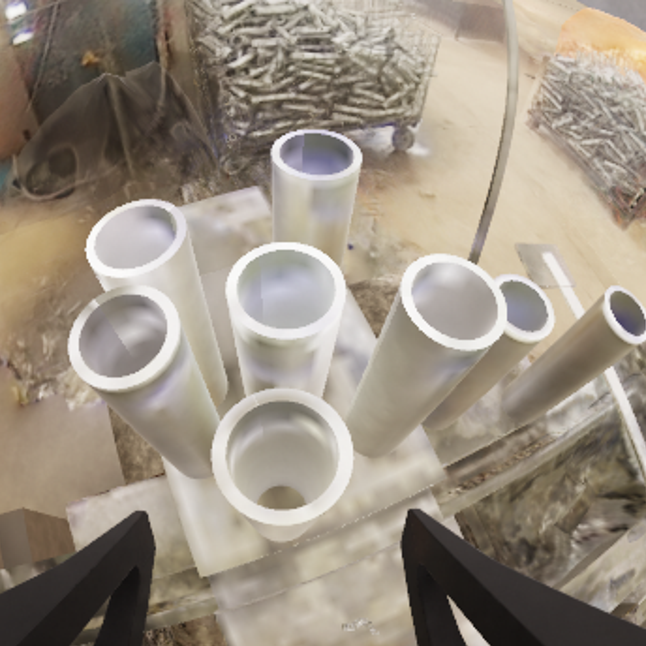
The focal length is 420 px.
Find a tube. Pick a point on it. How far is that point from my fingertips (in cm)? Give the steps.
Where the fingertips would meet: at (277, 532), depth ≈ 10.3 cm
Tube: at (280, 427), depth ≈ 16.1 cm
Forward = object depth − fingertip depth = 16.1 − 10.3 = 5.8 cm
Right of the fingertips ≈ 0.0 cm
Down from the fingertips ≈ -1.9 cm
Straight-line distance = √(forward² + right² + down²) = √(5.8² + 0.0² + (-1.9)²) = 6.1 cm
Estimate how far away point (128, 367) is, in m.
0.192
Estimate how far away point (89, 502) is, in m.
0.321
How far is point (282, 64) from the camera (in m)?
1.353
